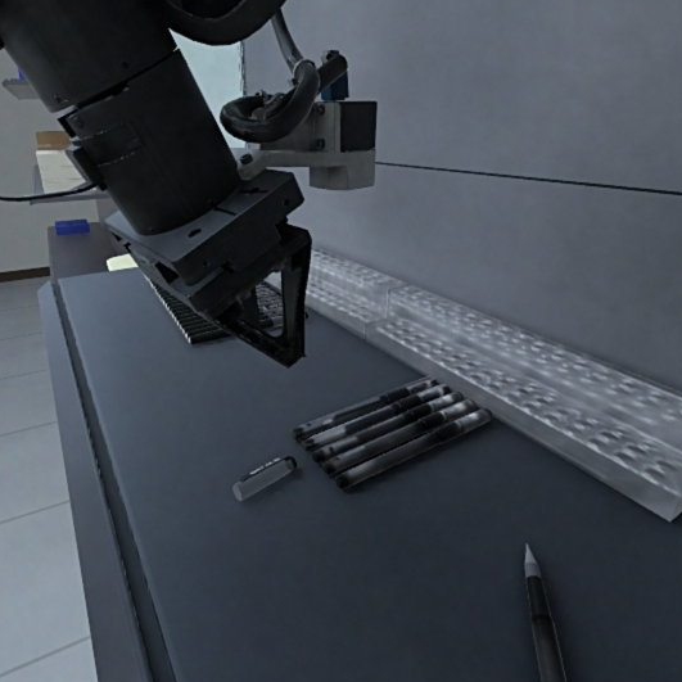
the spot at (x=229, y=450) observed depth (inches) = 14.0
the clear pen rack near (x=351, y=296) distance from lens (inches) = 23.1
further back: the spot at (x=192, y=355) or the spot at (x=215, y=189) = spot at (x=192, y=355)
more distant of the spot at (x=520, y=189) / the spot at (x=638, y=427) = spot at (x=520, y=189)
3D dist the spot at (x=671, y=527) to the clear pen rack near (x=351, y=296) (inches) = 14.8
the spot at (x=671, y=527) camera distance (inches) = 12.1
